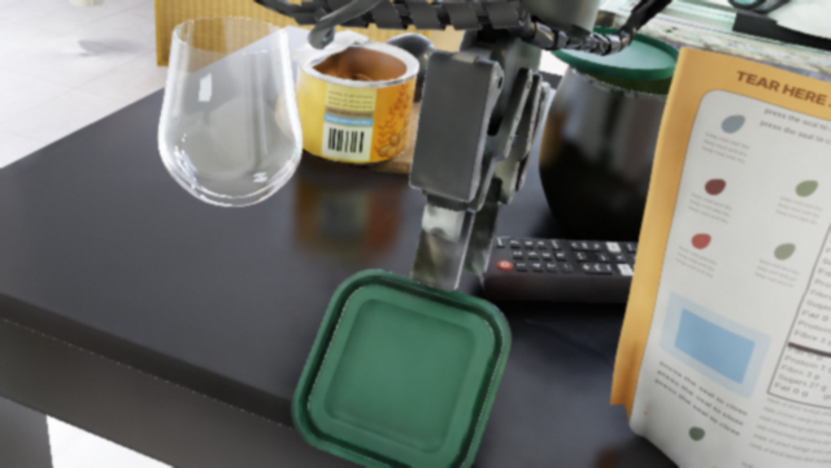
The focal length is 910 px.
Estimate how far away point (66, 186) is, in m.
0.589
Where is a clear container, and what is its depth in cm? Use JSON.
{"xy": [229, 122], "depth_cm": 53.8}
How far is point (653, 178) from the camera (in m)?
0.387
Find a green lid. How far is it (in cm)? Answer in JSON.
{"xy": [383, 398], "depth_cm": 42.2}
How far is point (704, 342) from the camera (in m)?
0.393
